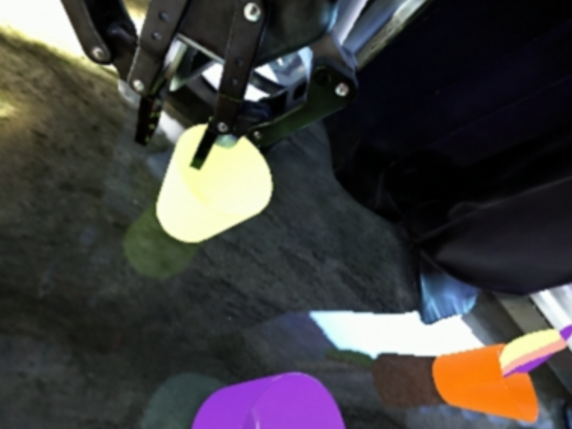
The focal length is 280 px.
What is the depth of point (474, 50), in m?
0.369
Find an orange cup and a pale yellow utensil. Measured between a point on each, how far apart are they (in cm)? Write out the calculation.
Orange cup: pixel (481, 393), depth ≈ 31.9 cm
Pale yellow utensil: pixel (524, 349), depth ≈ 29.0 cm
Difference in the image plane ≈ 6.7 cm
Depth difference = 31.9 − 29.0 = 2.9 cm
Total distance = √(difference in the image plane² + depth difference²) = √(6.7² + 2.9²) = 7.3 cm
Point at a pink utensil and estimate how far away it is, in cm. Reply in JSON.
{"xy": [551, 349], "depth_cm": 26.6}
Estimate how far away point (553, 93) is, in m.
0.371
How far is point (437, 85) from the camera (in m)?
0.397
